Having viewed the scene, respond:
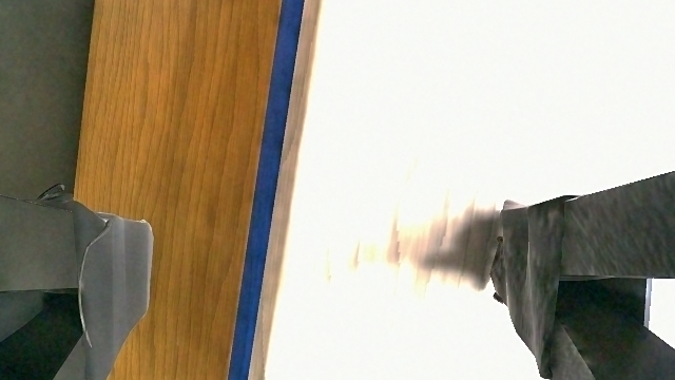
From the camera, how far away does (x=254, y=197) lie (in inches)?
4.60

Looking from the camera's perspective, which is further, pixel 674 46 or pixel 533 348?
pixel 674 46

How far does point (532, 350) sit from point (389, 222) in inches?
1.06

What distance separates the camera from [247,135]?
12.1 cm

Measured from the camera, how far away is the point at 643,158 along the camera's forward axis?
0.475ft

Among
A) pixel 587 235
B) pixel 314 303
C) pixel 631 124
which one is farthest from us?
pixel 631 124

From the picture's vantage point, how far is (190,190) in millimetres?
138

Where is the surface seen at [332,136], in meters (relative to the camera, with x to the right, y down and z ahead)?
(-0.001, -0.007, 0.109)

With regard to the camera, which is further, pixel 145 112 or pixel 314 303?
pixel 145 112

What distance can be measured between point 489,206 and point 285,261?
0.037 metres

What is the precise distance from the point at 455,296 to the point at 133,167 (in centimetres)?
7.5

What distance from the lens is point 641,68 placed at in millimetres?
139

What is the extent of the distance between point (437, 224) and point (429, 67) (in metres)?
0.024

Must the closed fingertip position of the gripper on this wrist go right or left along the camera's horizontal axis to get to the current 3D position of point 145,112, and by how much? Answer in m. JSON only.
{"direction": "left", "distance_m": 0.036}

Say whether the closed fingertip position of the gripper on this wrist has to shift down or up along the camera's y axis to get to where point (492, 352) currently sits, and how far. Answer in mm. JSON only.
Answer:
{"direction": "down", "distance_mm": 19}

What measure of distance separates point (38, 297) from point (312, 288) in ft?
0.121

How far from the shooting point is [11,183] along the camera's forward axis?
0.642ft

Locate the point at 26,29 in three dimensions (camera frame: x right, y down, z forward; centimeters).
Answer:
(-7.4, -3.9, 19.0)

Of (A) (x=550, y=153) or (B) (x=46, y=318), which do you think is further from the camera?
(A) (x=550, y=153)

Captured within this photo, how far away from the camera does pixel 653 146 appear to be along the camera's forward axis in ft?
0.478

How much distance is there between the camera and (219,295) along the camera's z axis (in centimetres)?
12.6

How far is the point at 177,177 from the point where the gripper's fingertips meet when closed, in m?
0.032

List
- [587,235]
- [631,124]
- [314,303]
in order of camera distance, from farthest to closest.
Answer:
[631,124] > [314,303] > [587,235]

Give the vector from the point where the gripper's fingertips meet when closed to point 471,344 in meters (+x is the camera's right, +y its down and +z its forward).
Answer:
(0.025, 0.017, 0.003)

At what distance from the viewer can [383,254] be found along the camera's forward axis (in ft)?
0.387

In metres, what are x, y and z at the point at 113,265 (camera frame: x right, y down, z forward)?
(-0.030, 0.010, 0.107)

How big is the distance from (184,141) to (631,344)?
0.270 ft
